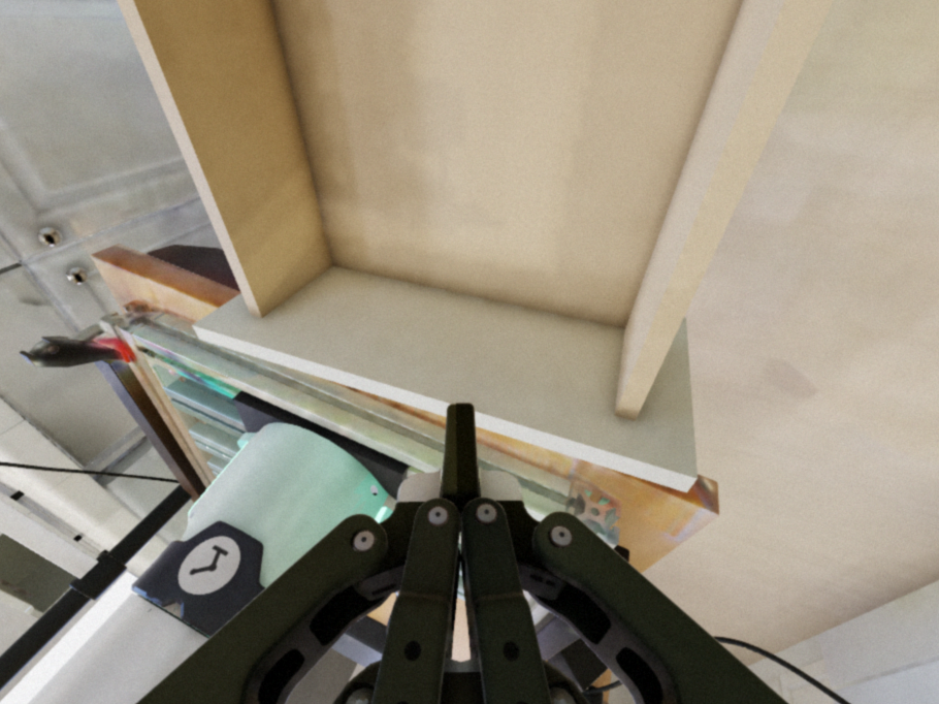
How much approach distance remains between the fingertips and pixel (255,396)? 15 centimeters or so.
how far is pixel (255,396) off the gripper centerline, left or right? 18 centimeters left to line up with pixel (255,396).
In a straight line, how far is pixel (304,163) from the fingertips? 25 centimeters.
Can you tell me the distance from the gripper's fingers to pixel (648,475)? Roughly 12 centimeters.
